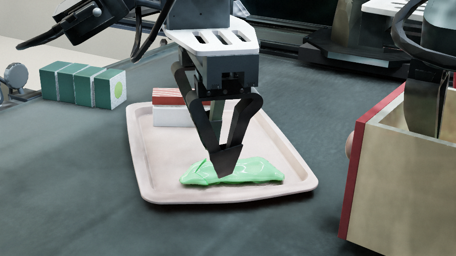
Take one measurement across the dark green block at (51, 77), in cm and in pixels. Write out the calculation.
Actual size ~ 5.0 cm
Endpoints: (44, 99), (57, 60)
Size in the image = sqrt((57 - 44)**2 + (99 - 60)**2) = 41 px
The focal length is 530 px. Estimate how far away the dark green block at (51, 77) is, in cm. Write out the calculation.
Distance = focal length * actual size / size in the image = 530 * 5.0 / 41 = 64.6 cm
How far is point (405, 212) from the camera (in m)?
0.327
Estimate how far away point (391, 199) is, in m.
0.331
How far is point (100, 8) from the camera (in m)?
0.354
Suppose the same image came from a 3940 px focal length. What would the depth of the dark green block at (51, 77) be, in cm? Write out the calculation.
Distance = focal length * actual size / size in the image = 3940 * 5.0 / 41 = 480.5 cm
